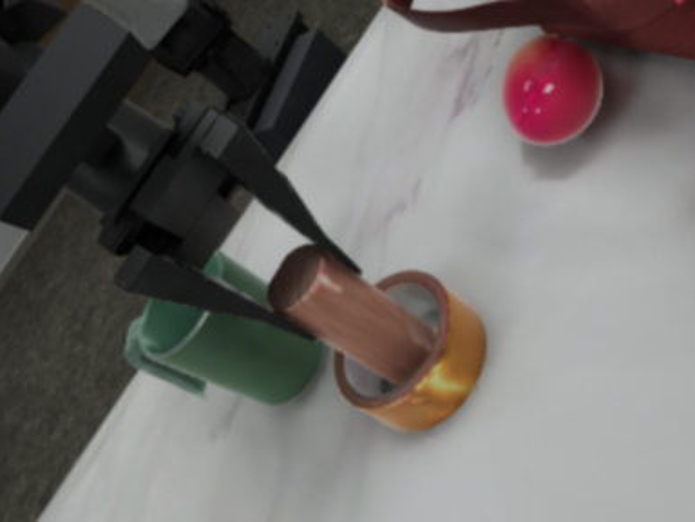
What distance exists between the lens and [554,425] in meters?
0.399

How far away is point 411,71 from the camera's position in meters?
0.680

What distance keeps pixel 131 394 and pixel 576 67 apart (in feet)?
1.722

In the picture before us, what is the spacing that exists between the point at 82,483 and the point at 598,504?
0.534m

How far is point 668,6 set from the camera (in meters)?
0.318

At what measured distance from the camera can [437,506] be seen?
0.427 meters

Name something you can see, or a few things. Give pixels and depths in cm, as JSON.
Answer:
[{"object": "tape roll", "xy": [453, 352], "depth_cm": 43.3}]

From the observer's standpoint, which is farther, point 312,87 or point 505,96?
point 312,87

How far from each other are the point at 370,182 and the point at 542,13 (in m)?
0.304

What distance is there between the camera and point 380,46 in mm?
743

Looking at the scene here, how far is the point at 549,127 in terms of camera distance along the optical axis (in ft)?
1.493

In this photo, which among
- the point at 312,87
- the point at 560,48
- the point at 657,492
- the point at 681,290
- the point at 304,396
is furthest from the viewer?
the point at 312,87

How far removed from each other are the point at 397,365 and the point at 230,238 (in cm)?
37.2

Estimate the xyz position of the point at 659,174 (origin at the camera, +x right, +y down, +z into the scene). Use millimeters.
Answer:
(182, -50, 431)

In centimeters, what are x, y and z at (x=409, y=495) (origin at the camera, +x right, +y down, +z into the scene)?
(3.7, 14.0, 44.5)

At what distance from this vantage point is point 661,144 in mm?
441

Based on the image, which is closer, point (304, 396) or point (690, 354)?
point (690, 354)

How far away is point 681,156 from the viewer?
42.7 cm
